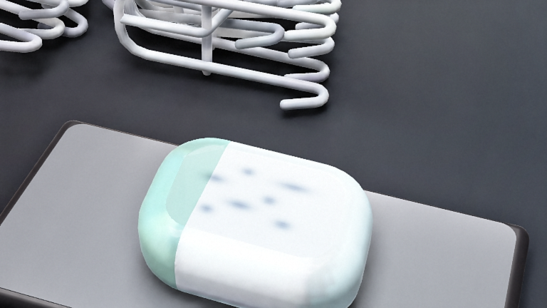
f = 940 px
- I'm checking: the white wire hook located at [25, 47] further than 70 cm from the camera?
= No
- What depth would a depth sensor at the camera report for pixel [223, 204]? Give it in cm. Number only.
= 23.9
- Compute the depth of pixel [240, 3] in camera coordinates. Give it in cm. Number only.
= 29.6
- Need depth of pixel [186, 153] from the camera. Give it in cm. Number only.
= 25.2
- How far into the scene is pixel [309, 194], counting from the camera? Give it in cm. Number only.
= 24.2
- What's the z-distance of pixel [292, 172] from the camera? Give it in cm. Number only.
= 24.8
